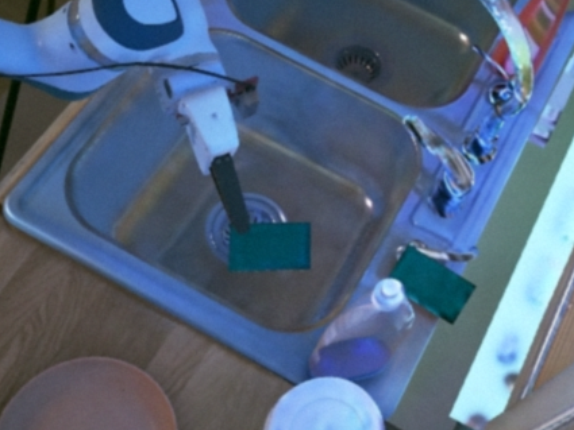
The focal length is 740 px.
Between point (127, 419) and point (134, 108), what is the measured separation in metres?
0.434

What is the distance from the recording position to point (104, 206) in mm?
1107

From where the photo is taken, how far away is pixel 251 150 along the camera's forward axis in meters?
1.234

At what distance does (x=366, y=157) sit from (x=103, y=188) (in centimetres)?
39.5

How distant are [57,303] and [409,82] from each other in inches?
28.71

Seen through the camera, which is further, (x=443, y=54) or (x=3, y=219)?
(x=443, y=54)

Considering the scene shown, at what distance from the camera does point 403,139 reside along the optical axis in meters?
1.062

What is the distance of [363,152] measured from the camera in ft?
3.774

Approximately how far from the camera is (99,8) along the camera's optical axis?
803 millimetres

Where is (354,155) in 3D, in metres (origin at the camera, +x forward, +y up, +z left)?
(1.168, 0.093, -0.106)

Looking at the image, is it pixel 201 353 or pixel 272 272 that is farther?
pixel 272 272

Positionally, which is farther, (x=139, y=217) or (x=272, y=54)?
(x=139, y=217)

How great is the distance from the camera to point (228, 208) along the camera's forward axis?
89.9 centimetres

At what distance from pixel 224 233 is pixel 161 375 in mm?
363

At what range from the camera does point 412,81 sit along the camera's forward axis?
4.344 feet

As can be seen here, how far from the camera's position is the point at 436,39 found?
1365 millimetres

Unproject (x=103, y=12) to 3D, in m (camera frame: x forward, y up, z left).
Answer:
(0.803, 0.213, 0.193)
